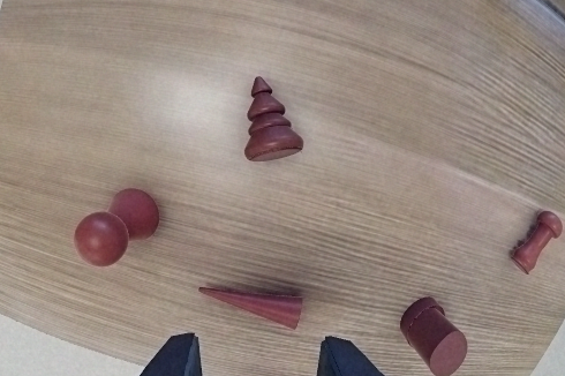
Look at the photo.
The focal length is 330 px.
> What lateral offset do the fingertips have to make up to be aligned with the red knobbed rod in centimetres? Digits only. Use signs: + is right.
22.4
> Approach-axis distance from fingertips to the red knobbed rod, please. Report lengths in centimetres. Digits only.
8.5
> left or right of the gripper, the red cylinder at (434, 333)?
right
> How much more forward travel do the fingers need to be level with the red cone in centimetres? Digits only.
9.0
> Looking at the image, is the red disc at (417, 308) situated on the gripper's left or right?
right
